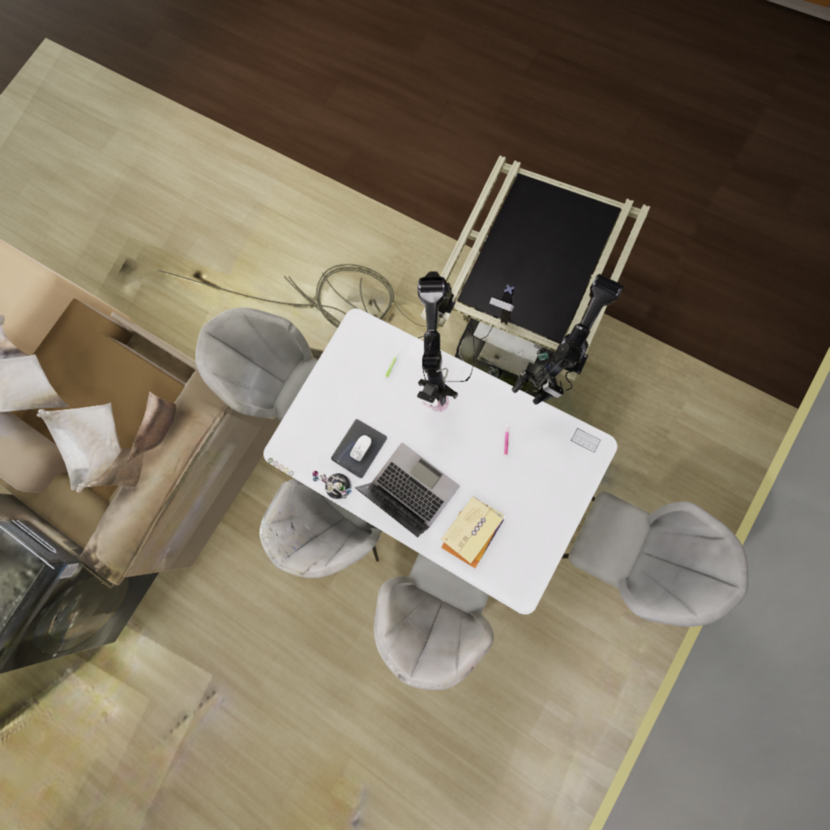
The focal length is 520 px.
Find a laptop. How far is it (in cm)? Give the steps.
Location: (399, 484)
Endpoints: (382, 467), (440, 513)
Span in pixels = sqrt((440 - 382)^2 + (513 - 467)^2) = 74 px
Real span: about 29.4 cm
Depth = focal length * real span / span in pixels = 520 * 29.4 / 74 = 206.6 cm
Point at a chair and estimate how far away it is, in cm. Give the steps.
Location: (443, 643)
Endpoints: (377, 597), (481, 659)
Span in pixels = sqrt((481 - 377)^2 + (659 - 597)^2) = 121 px
Real span: about 43.4 cm
Depth = focal length * real span / span in pixels = 520 * 43.4 / 121 = 186.5 cm
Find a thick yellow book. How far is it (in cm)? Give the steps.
Location: (467, 545)
Endpoints: (455, 551), (488, 507)
Span in pixels = sqrt((488 - 455)^2 + (551 - 507)^2) = 55 px
Real span: about 20.5 cm
Depth = focal length * real span / span in pixels = 520 * 20.5 / 55 = 193.8 cm
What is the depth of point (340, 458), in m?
2.145
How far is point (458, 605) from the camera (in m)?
2.250
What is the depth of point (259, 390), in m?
2.447
